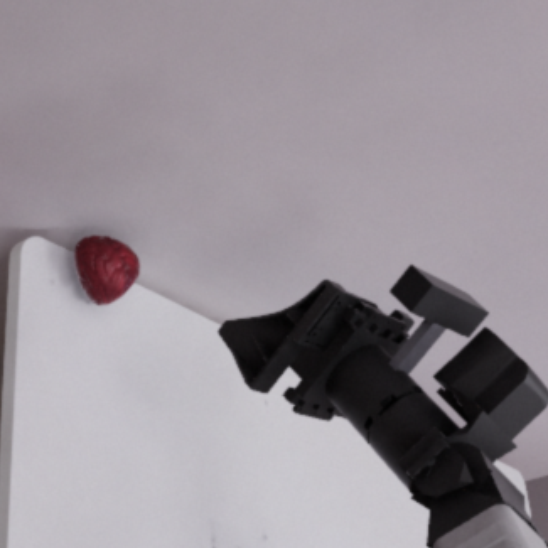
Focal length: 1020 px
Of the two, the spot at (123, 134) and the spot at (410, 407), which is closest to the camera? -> the spot at (410, 407)
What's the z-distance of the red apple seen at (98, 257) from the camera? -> 1036 mm
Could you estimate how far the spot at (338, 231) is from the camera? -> 1123 mm
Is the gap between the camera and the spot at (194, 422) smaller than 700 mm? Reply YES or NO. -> NO
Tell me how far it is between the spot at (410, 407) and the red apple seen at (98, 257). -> 433 mm
